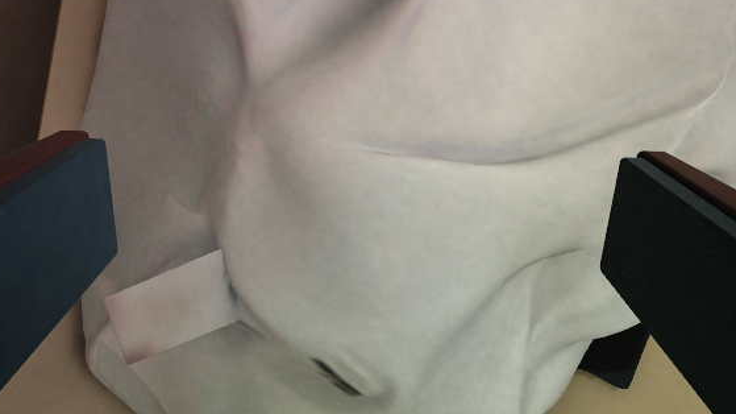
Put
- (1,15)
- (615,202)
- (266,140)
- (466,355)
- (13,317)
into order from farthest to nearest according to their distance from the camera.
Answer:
1. (1,15)
2. (466,355)
3. (266,140)
4. (615,202)
5. (13,317)

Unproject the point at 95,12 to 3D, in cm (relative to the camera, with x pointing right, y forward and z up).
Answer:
(-14.7, 33.4, 10.5)

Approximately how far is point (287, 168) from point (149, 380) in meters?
0.13

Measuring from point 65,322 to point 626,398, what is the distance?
26.7cm

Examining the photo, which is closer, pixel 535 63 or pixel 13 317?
pixel 13 317

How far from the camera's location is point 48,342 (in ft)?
0.96

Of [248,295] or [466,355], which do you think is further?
[466,355]

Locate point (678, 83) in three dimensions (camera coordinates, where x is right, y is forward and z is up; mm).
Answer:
(103, 208, 41)

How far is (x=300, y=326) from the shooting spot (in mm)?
211

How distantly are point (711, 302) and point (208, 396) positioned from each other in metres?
0.22

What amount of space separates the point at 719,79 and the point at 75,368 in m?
0.29

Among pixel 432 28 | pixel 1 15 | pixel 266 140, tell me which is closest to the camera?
pixel 432 28

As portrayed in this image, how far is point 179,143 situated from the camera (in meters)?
0.25

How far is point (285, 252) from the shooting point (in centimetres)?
21.0

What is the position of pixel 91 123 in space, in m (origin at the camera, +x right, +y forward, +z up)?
(-0.138, 0.308, 0.042)

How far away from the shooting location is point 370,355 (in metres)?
0.21

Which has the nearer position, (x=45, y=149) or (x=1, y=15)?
(x=45, y=149)

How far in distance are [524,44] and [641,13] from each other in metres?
0.04

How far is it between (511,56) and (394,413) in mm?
135

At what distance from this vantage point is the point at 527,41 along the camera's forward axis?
0.661 feet

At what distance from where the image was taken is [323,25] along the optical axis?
0.22 meters

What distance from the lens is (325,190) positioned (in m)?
0.20

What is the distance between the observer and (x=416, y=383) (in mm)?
230
